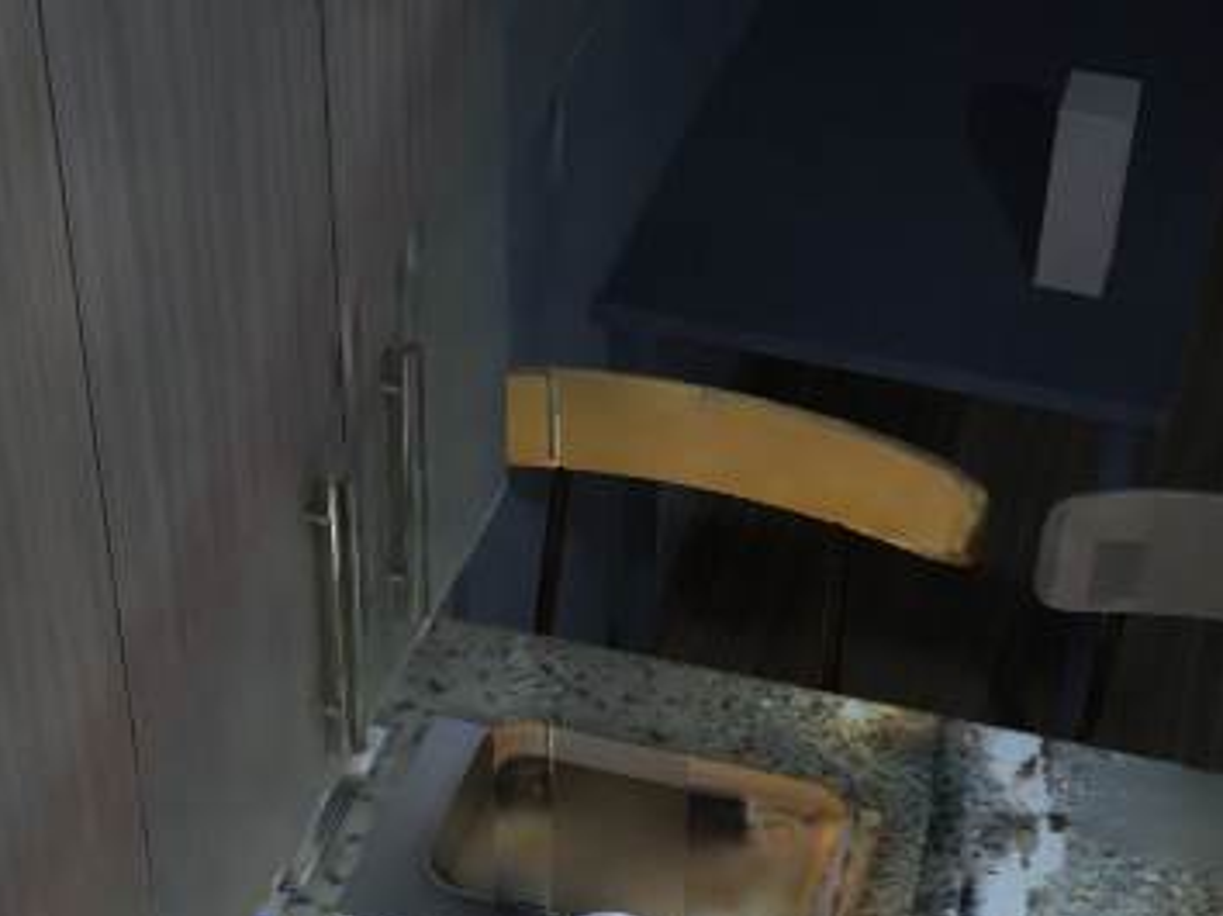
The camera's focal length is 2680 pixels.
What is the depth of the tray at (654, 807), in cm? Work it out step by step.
Actual size ≈ 29.7 cm
Edge pixels: (454, 795), (825, 881)
Size in the image = √((825 - 454)² + (881 - 795)²) = 381 px
Distance from the camera = focal length × actual size / size in the image = 2680 × 29.7 / 381 = 208.9 cm
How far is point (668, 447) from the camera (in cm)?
245.6
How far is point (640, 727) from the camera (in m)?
2.207
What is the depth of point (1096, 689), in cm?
246.5
